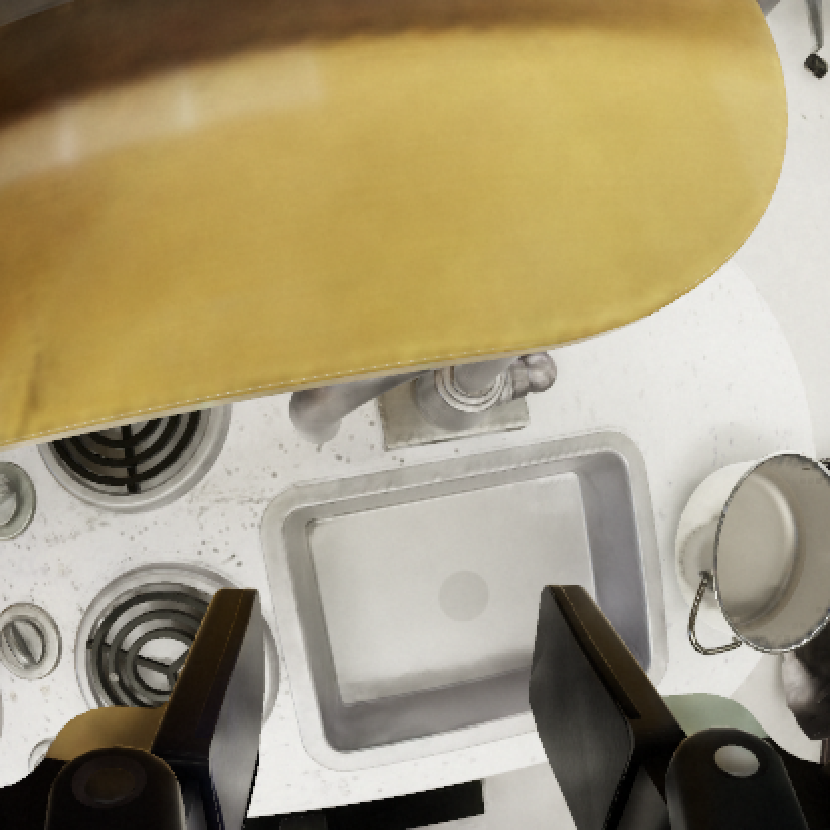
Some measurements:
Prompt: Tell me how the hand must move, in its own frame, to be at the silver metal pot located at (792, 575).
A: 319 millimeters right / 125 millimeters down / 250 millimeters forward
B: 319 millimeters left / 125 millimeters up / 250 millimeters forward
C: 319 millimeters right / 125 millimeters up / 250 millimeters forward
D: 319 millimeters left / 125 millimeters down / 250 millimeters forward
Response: A: 319 millimeters right / 125 millimeters down / 250 millimeters forward

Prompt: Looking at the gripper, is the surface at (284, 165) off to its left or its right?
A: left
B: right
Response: A: left

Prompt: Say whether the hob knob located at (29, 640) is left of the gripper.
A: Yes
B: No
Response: A: Yes

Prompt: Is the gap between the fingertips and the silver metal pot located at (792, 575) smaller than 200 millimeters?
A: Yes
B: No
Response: B: No

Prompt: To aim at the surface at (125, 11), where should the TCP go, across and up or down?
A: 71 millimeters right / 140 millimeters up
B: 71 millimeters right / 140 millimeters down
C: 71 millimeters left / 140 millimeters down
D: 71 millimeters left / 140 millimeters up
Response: D: 71 millimeters left / 140 millimeters up

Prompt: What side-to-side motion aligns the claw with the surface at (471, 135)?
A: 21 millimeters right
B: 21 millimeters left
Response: A: 21 millimeters right

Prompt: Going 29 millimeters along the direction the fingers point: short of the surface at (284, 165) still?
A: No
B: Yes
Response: B: Yes

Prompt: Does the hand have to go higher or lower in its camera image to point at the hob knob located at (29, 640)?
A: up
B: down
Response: B: down

